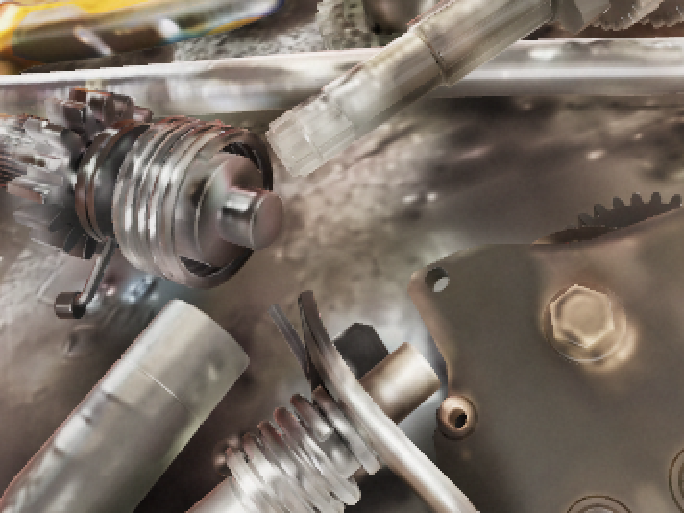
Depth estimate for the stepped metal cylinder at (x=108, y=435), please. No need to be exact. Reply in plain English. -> The depth is 0.16 m.
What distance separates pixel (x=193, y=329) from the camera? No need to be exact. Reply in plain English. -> 0.17 m or so.
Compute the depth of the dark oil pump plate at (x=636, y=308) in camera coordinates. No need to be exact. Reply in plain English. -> The camera is 0.14 m from the dark oil pump plate at (x=636, y=308).
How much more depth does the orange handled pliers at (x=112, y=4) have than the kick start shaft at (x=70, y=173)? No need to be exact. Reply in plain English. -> That's about 0.08 m.
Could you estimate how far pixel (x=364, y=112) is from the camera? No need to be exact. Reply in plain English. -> 0.19 m, roughly.
